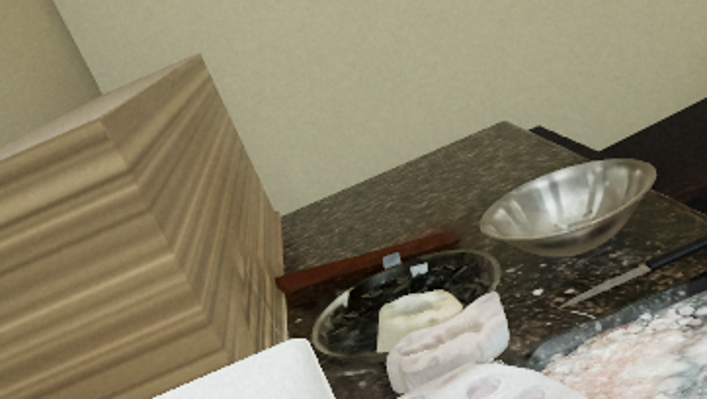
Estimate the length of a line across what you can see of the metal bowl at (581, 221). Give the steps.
Physical size: about 21.4 cm
Edge pixels: (490, 238), (652, 184)
Apparent size = sqrt((652 - 490)^2 + (238 - 184)^2) = 171 px
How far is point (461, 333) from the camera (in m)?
0.890
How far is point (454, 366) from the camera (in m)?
0.884
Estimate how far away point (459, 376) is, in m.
0.804
